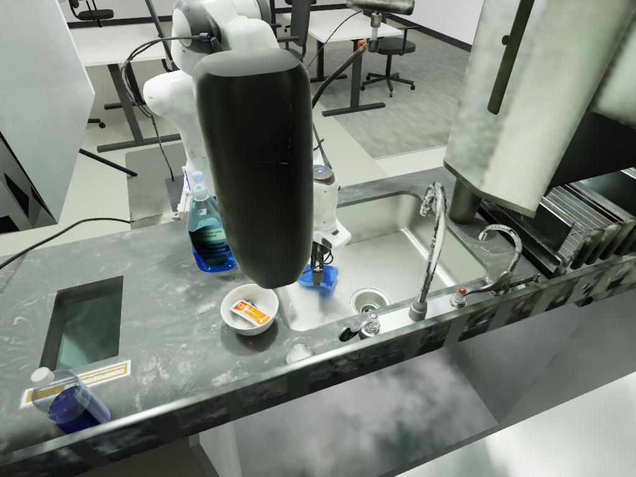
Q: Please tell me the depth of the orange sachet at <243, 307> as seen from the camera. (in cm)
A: 77.9 cm
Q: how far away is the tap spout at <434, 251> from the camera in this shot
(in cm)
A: 63.2 cm
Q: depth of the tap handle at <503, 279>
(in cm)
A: 75.5 cm
